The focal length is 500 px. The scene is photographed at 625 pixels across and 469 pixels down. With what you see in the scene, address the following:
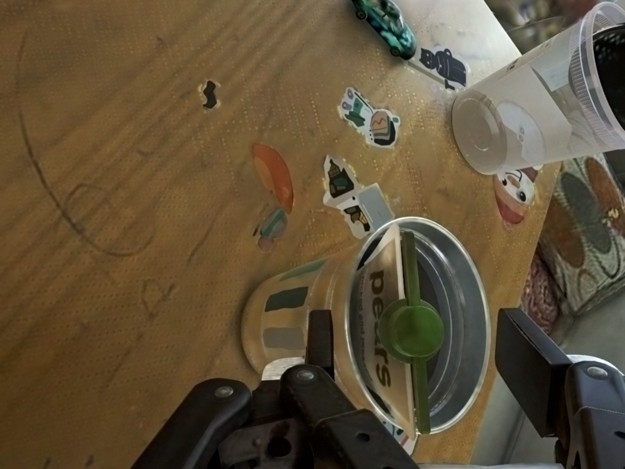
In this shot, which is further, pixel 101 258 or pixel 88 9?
pixel 88 9

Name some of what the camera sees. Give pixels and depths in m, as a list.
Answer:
- clear plastic container (556, 122): 0.386 m

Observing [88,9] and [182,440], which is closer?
[182,440]

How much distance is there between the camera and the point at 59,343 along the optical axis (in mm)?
251

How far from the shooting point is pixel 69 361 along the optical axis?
25.2cm

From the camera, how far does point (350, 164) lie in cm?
39.0

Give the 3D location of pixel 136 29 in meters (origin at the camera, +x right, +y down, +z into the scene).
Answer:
(-0.108, -0.126, 0.306)

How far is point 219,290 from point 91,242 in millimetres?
79

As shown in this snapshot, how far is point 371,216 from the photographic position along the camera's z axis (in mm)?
392

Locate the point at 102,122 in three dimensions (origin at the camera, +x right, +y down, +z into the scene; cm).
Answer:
(-12.0, -6.4, 28.4)

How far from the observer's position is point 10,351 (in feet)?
0.784

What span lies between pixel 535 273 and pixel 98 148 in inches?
52.58

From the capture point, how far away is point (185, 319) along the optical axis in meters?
0.291

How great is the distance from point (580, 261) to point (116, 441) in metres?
1.377

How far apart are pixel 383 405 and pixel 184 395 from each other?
0.369ft

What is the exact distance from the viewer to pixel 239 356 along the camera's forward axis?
30.6cm

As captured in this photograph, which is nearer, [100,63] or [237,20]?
[100,63]

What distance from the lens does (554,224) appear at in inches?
52.75
